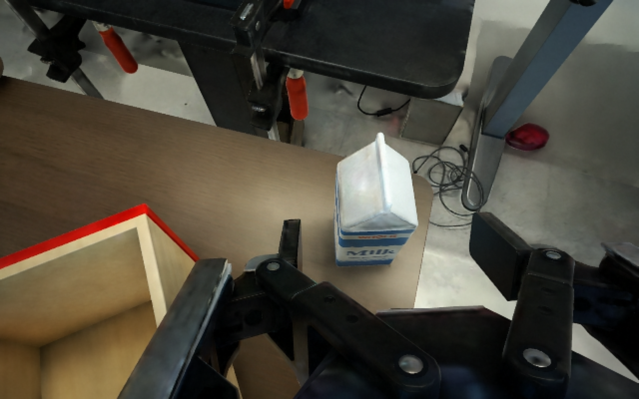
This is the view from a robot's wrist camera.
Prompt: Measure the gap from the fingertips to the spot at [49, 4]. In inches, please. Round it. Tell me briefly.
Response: The spot at [49, 4] is 16 in away.

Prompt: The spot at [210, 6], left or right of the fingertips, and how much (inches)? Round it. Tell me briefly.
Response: Should be 5 in to the left.

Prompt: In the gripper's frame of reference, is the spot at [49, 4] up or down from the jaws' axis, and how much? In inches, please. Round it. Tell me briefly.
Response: The gripper should go 5 in up.

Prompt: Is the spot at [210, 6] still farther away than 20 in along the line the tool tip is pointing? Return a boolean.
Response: False

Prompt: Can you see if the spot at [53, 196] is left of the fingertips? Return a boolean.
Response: True

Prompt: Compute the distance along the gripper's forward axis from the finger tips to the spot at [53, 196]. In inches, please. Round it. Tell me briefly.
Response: 4 in more.

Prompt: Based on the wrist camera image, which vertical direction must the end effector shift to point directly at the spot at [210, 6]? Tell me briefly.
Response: In the picture, up.

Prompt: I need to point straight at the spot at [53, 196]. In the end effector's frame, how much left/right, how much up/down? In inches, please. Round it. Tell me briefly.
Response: It's 9 in to the left and 1 in down.

